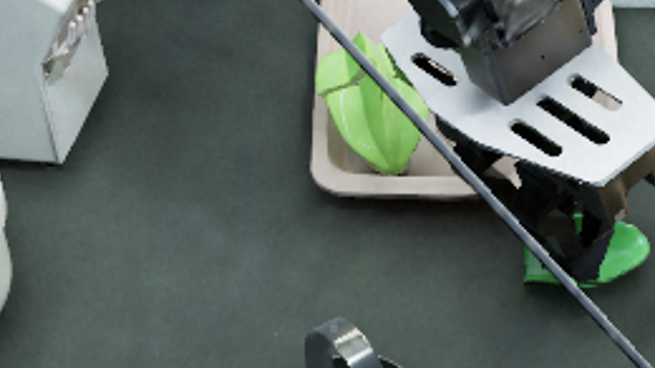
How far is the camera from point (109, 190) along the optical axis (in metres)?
0.929

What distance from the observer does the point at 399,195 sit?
2.923ft

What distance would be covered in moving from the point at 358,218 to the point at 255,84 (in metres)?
0.117

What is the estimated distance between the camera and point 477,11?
0.710 metres

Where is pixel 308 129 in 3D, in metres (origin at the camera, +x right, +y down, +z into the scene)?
(-0.009, -0.027, 0.949)

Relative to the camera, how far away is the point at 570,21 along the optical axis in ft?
2.501

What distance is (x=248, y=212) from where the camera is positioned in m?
0.908

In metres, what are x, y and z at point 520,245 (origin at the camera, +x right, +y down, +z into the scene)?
(0.089, 0.028, 0.875)

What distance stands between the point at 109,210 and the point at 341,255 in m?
0.119

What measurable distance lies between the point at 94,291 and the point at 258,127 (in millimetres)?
131

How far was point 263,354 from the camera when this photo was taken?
33.07 inches

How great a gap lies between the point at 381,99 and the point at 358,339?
182mm

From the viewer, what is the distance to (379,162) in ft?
2.951

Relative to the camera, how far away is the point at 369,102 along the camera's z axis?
906 mm

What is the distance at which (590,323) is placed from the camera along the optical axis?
2.741ft

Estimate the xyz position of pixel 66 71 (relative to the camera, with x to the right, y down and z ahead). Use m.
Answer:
(-0.127, -0.055, 0.931)
